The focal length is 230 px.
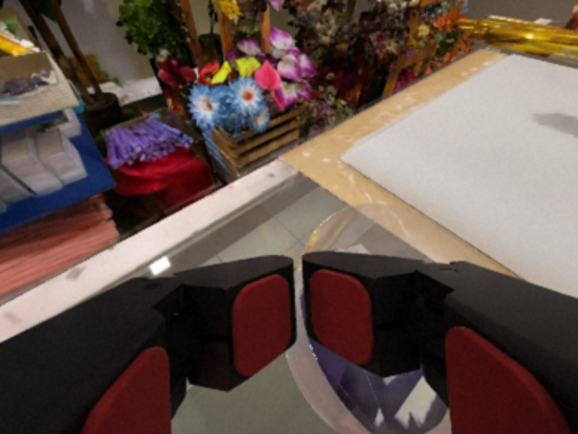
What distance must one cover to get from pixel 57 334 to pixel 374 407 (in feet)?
0.518

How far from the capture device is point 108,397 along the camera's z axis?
43 millimetres

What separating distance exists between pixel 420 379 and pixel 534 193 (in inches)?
11.12

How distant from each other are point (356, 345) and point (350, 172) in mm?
241

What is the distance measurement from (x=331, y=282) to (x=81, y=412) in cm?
8.2

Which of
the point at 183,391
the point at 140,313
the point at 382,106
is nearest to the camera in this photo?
the point at 140,313

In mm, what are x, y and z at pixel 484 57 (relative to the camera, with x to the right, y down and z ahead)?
(504, -423, 559)

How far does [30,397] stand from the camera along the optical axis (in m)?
0.039

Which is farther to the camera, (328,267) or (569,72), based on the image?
(569,72)

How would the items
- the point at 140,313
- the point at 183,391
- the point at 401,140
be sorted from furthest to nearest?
the point at 401,140 > the point at 183,391 > the point at 140,313

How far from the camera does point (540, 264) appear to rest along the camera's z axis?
23.3 centimetres

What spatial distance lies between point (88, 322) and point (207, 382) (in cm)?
5.0

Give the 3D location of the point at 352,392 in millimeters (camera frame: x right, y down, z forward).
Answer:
(36, 98, 148)

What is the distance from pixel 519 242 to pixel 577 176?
0.554 ft

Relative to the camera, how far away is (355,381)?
151 mm

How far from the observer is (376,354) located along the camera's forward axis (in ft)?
0.313

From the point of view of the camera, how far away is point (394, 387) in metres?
0.153

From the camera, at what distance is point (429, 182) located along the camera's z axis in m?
0.291

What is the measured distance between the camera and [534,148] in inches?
13.27

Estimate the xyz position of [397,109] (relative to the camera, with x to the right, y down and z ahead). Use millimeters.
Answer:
(195, -204, 400)

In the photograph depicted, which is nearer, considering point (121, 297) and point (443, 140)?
point (121, 297)

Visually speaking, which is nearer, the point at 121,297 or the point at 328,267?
the point at 121,297

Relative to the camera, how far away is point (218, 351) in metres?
0.090
